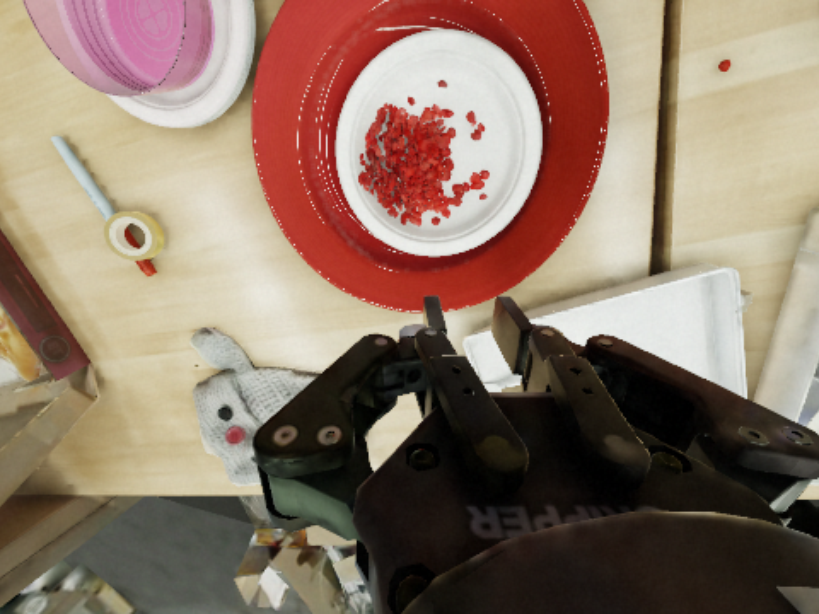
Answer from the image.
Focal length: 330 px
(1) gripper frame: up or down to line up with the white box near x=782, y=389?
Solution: down
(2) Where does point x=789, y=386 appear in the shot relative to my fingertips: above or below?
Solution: below
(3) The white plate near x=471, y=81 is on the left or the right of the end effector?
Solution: right
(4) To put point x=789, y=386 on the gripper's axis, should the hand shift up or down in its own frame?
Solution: down
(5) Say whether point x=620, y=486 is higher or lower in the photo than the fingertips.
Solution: lower
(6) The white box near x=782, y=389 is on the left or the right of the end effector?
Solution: right
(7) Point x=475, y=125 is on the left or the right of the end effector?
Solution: right
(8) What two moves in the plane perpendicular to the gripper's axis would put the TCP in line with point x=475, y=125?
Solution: right by 2.5 cm; up by 9.3 cm
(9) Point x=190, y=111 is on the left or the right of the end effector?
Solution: left
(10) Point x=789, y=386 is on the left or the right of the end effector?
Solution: right
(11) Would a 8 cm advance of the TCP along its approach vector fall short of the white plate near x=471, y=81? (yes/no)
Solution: yes
